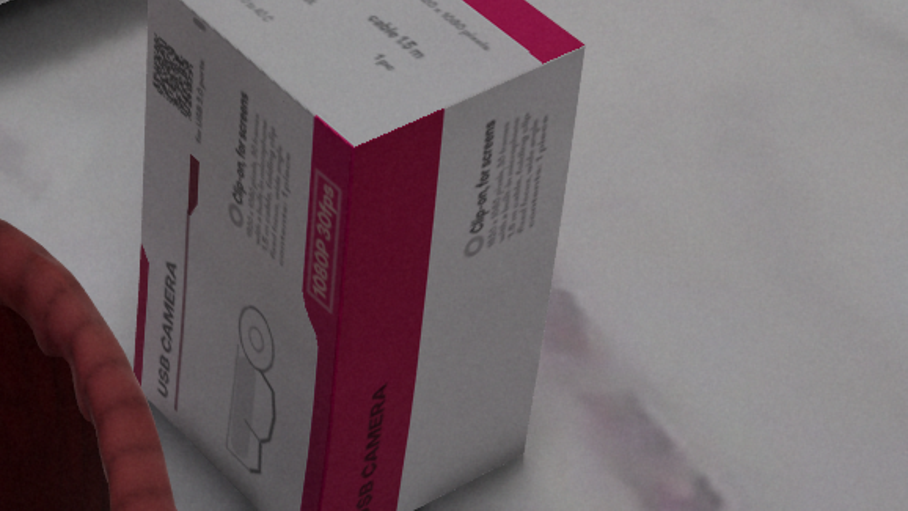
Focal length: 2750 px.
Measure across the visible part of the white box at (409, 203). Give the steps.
Real size ≈ 10.0 cm
Edges: (143, 193), (562, 209)
Size in the image = √((562 - 143)² + (209 - 193)²) = 419 px
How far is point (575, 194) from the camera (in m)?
0.768
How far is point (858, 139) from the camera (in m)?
0.794
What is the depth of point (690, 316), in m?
0.729
